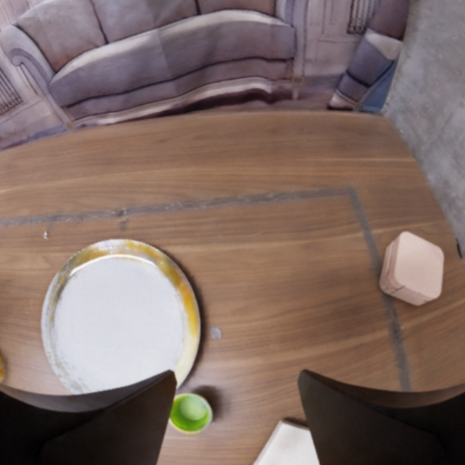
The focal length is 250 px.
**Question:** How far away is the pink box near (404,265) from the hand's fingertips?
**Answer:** Around 32.5 cm.

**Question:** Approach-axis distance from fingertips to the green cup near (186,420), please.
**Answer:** Around 7.5 cm.

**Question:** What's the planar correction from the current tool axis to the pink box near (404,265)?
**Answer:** Right: 25.1 cm; down: 6.5 cm.

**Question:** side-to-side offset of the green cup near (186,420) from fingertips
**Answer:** Left: 6.3 cm.

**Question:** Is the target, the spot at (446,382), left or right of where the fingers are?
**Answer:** Right.

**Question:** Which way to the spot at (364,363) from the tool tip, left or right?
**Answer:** Right.

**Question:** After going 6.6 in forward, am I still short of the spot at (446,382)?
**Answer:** Nope.

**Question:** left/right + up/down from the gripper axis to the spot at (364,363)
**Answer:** Right: 18.6 cm; down: 18.9 cm.

